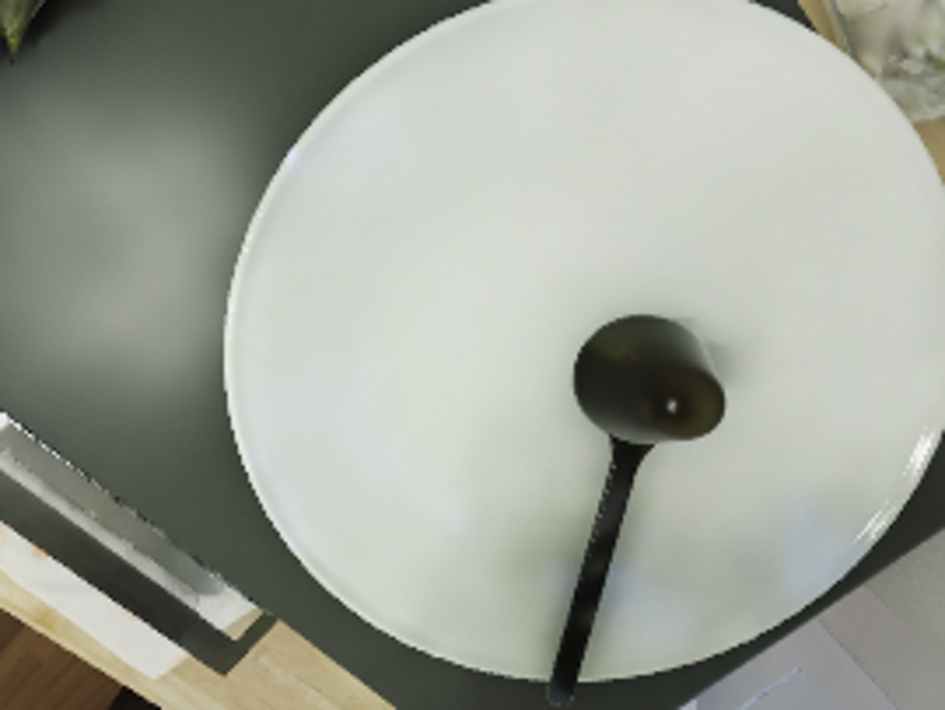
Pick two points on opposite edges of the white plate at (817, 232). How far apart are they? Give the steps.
Actual size ~ 17.3 cm
Edges: (332, 592), (858, 67)
Size in pixels = sqrt((858 - 332)**2 + (592 - 67)**2) = 743 px
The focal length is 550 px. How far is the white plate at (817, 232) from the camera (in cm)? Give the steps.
Distance = focal length * actual size / size in pixels = 550 * 17.3 / 743 = 12.8 cm
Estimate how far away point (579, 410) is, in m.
0.148
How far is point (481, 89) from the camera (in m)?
0.118
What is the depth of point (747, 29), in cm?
10.9
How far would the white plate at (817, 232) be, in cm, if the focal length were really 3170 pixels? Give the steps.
Distance = focal length * actual size / size in pixels = 3170 * 17.3 / 743 = 73.8 cm
